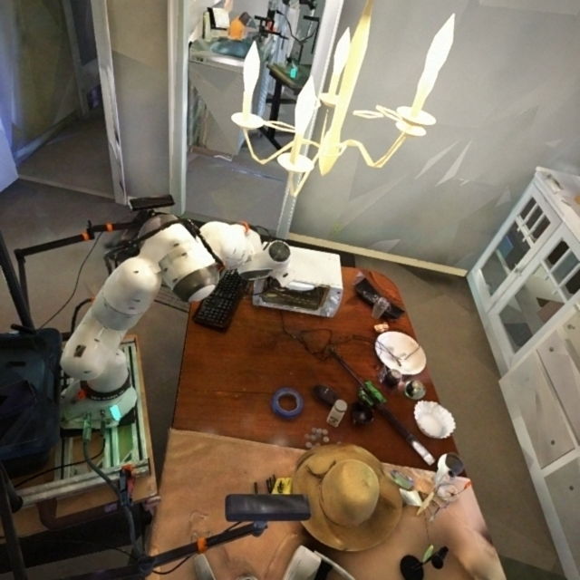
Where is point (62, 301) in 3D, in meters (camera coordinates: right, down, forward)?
(-1.457, 0.072, 2.516)

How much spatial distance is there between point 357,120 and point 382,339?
1.728 metres

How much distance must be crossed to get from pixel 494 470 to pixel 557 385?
0.605 metres

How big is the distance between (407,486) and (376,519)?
0.478 feet

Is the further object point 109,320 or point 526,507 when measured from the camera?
point 526,507

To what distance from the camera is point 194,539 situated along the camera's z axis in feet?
3.520

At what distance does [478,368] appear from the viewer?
2.812 meters

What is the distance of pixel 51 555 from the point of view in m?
1.607

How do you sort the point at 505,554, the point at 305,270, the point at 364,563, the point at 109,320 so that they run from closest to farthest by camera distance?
the point at 109,320
the point at 364,563
the point at 305,270
the point at 505,554

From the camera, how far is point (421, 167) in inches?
115.20

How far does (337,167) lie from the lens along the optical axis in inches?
117.49

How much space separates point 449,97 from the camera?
258.7 centimetres

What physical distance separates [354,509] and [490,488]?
1.518 meters

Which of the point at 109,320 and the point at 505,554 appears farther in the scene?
the point at 505,554

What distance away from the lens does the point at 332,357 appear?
1.550 metres

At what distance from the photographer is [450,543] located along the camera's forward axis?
1.195 meters

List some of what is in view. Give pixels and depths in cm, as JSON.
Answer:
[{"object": "straw hat", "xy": [356, 495], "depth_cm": 109.7}, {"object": "white vr headset", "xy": [295, 570], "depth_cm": 99.4}, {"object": "white plate", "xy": [401, 343], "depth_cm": 174.0}, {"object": "blue masking tape", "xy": [285, 414], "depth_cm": 136.2}]

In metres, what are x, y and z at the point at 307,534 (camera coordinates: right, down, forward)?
(0.051, 0.705, 1.136)
